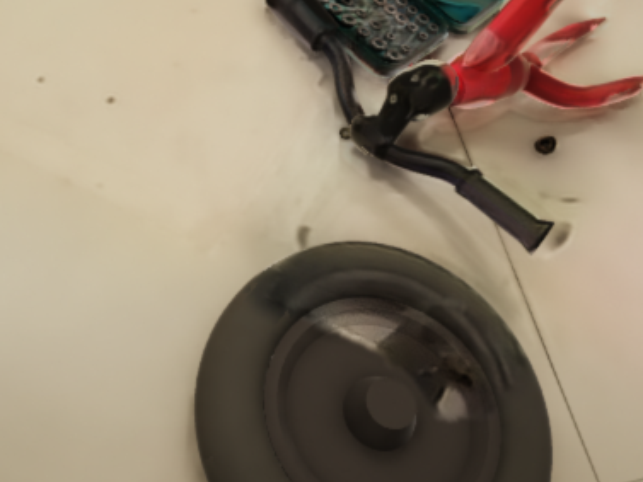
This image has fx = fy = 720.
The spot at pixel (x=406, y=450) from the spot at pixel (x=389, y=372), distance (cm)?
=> 6.4 centimetres
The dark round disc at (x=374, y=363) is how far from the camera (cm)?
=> 59.4 centimetres
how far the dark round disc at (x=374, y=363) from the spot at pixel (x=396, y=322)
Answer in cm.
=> 4.2 centimetres
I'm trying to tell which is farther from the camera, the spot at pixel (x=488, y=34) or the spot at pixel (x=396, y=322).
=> The spot at pixel (x=488, y=34)
